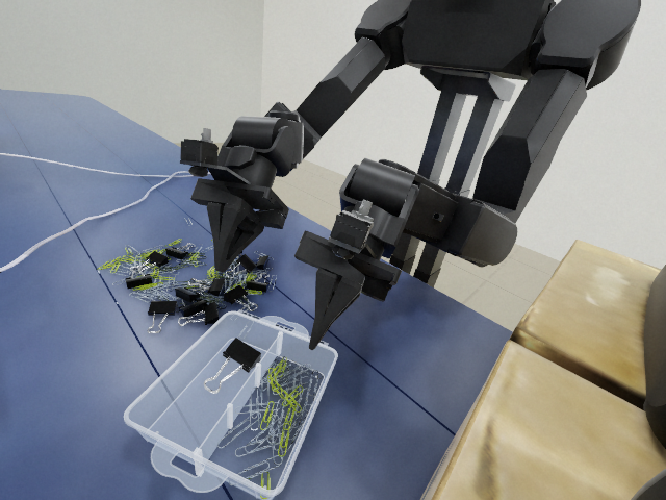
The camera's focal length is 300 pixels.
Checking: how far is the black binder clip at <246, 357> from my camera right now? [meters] The black binder clip at <246, 357> sits 0.348m from the camera.
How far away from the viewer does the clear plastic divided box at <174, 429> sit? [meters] The clear plastic divided box at <174, 429> lies at roughly 0.280m from the camera.
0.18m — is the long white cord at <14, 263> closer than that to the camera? No
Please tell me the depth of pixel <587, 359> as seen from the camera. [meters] In this image, the depth of pixel <587, 359> is roughly 0.211m.
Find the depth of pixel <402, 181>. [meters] Pixel <402, 181> appears at a camera distance of 0.301m.
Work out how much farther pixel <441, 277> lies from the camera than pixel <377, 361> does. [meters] Pixel <441, 277> sits deeper in the scene than pixel <377, 361>, by 1.692m.
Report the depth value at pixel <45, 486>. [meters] Measured from the camera, pixel <45, 486> is 0.233m away.
